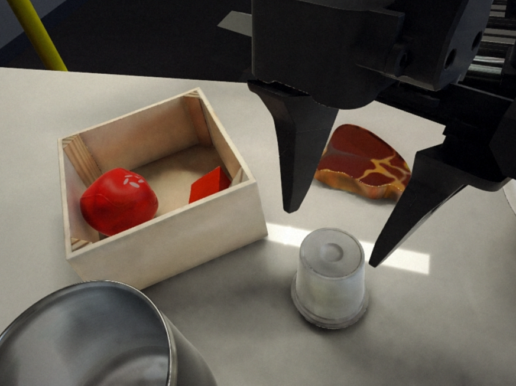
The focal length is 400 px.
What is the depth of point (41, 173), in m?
0.42
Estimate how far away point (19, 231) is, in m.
0.36
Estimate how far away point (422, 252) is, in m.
0.28
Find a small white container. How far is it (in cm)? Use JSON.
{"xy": [324, 272], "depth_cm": 22.9}
